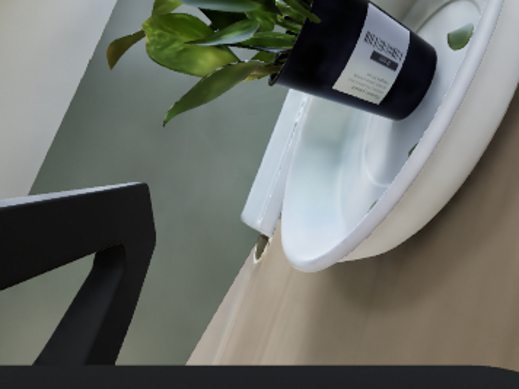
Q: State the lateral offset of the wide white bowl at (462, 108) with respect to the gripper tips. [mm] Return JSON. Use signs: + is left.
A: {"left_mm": -54}
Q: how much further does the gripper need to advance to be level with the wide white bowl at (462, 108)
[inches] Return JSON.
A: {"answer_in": 4.8}
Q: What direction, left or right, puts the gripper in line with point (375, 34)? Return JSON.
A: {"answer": "right"}
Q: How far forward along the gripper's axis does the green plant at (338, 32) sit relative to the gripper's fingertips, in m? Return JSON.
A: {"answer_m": 0.231}
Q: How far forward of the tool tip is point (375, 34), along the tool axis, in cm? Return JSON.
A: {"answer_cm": 24.1}
